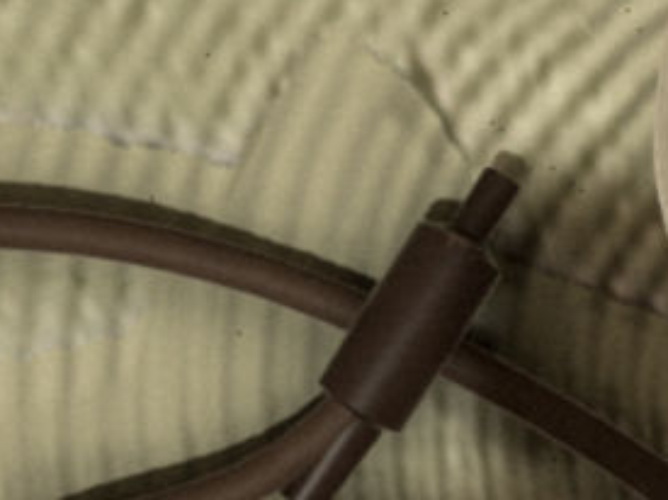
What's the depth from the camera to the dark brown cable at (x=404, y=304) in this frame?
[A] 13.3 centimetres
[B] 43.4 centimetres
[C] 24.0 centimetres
[A] 13.3 centimetres

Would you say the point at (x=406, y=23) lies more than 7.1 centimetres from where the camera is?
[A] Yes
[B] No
[A] Yes

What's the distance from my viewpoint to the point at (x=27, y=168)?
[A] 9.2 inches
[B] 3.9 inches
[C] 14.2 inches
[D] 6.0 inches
[D] 6.0 inches

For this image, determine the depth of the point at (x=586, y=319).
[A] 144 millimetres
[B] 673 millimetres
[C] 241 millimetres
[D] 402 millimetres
[A] 144 millimetres

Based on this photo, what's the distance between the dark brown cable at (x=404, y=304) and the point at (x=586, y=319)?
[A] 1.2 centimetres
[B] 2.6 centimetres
[B] 2.6 centimetres

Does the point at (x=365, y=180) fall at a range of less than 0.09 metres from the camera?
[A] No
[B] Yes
[A] No

